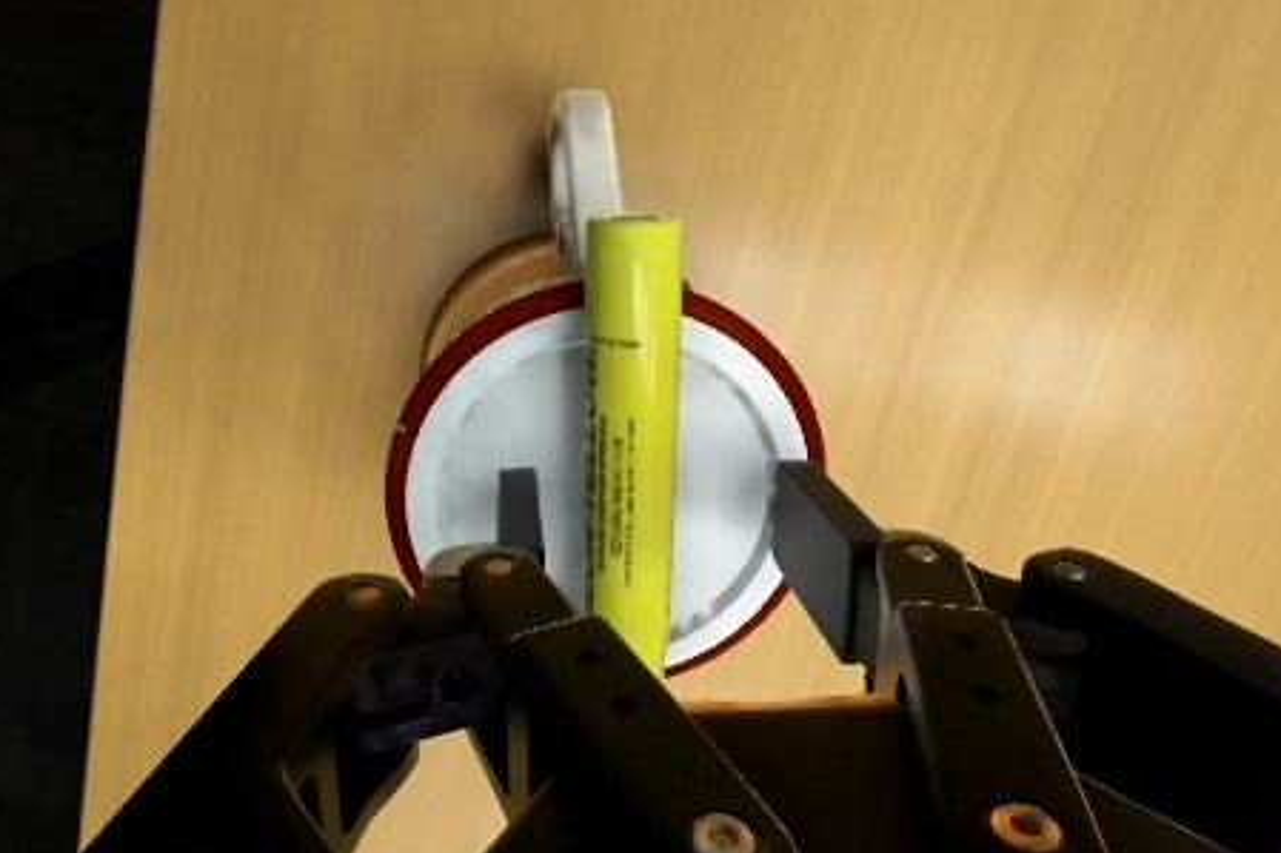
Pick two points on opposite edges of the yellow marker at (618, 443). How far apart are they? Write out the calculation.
Actual size ≈ 1.7 cm
Edges: (585, 443), (675, 443)
Size in pixels = 675 − 585 = 90 px
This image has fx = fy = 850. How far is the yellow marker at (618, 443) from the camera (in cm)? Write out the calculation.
Distance = focal length × actual size / size in pixels = 850 × 1.7 / 90 = 16.1 cm
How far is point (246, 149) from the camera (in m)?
0.243
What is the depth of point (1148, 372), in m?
0.274
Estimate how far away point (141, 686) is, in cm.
28.7
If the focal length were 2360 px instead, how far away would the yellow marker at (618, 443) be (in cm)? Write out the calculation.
Distance = focal length × actual size / size in pixels = 2360 × 1.7 / 90 = 44.6 cm
